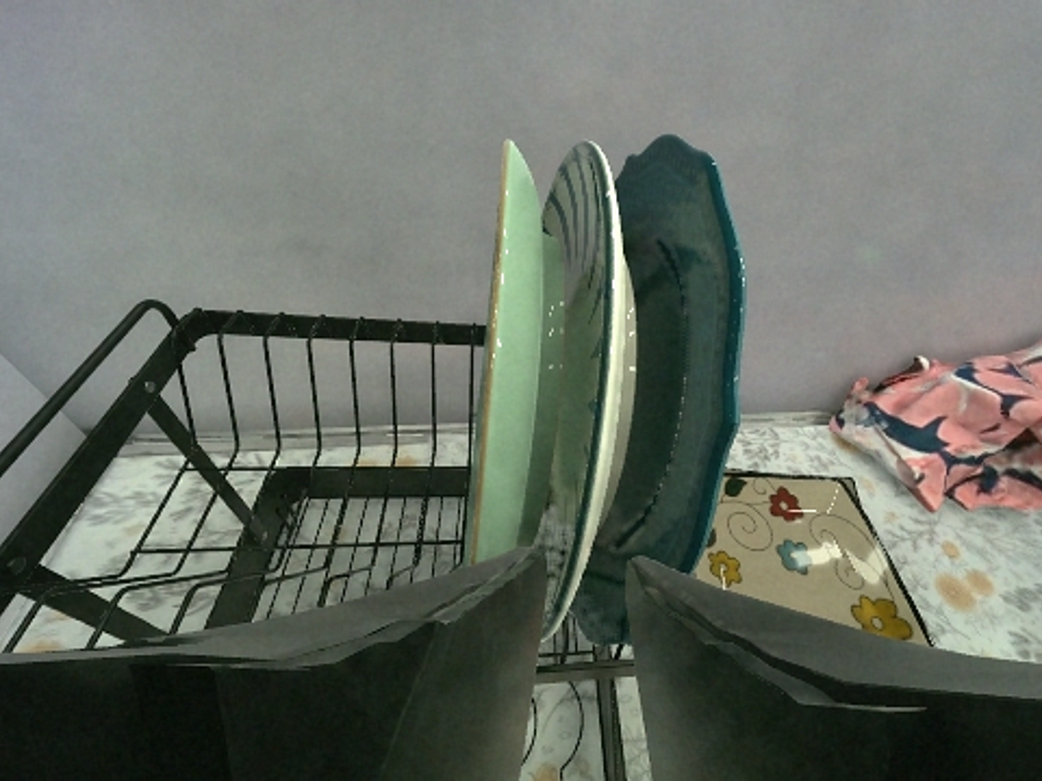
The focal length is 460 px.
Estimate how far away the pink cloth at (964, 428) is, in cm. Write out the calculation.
Real size ≈ 18.1 cm
Opposite edges: (956, 364), (976, 509)
Apparent size = √((976 - 956)² + (509 - 364)²) = 146 px
Depth = focal length × real size / apparent size = 460 × 18.1 / 146 = 57.0 cm
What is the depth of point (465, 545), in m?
0.250
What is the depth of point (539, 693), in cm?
37.9
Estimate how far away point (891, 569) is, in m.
0.453
